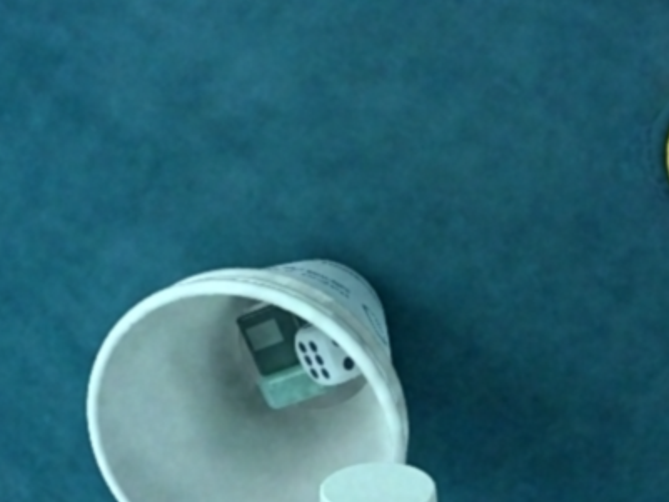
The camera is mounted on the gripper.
Please report the distance between the lens and pixel x=387, y=312.
8.3 inches
distance camera pixel x=352, y=42
7.9 inches
Give me the depth of pixel x=64, y=47.
8.6 inches
distance from pixel x=534, y=182 to pixel x=120, y=145?
6.3 inches
Is pixel x=534, y=182 less than 10 inches out from the lens?
Yep
Let me know the depth of pixel x=120, y=145.
8.6 inches
